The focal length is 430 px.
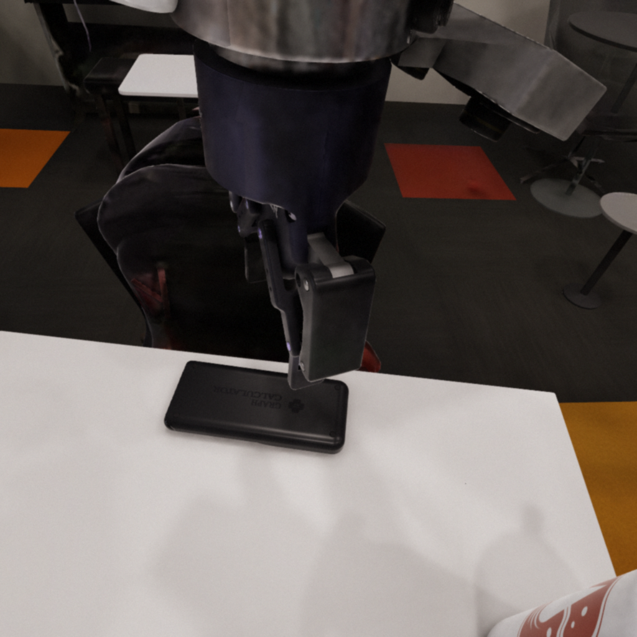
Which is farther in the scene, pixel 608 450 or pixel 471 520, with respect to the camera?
pixel 608 450

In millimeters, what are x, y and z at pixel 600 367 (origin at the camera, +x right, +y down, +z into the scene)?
(995, 172, 1500)

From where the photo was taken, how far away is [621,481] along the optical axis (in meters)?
1.216

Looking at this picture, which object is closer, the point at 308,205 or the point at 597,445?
the point at 308,205

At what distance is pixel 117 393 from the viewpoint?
18.94 inches

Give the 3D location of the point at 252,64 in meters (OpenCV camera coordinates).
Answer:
(-0.022, -0.083, 0.139)

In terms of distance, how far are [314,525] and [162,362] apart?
258 millimetres

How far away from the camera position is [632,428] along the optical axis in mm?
1338

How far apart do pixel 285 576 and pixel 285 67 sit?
1.266 ft

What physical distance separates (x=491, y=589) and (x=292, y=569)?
17.6 centimetres

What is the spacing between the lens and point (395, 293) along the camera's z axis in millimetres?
1688

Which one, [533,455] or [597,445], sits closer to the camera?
[533,455]

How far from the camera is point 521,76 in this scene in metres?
0.145

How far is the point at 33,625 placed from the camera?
337mm

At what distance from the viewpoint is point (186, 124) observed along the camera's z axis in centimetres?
52.3

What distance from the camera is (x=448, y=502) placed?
0.424 m

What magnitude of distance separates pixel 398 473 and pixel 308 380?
29.2 centimetres
